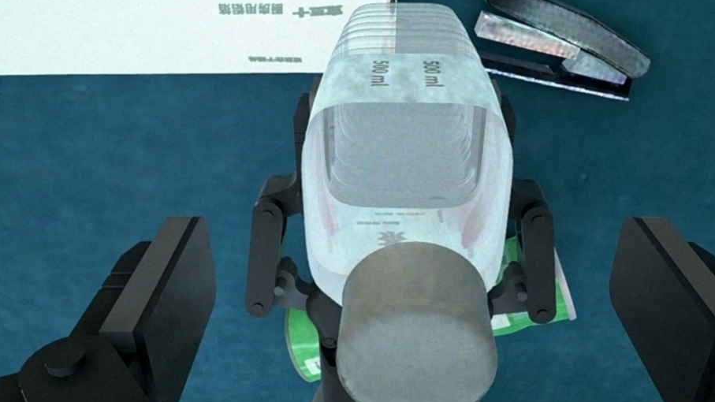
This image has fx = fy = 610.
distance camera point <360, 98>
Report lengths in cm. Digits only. 16.8
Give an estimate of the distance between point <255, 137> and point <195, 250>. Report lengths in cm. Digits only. 32.4
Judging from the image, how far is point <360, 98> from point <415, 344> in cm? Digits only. 7.9
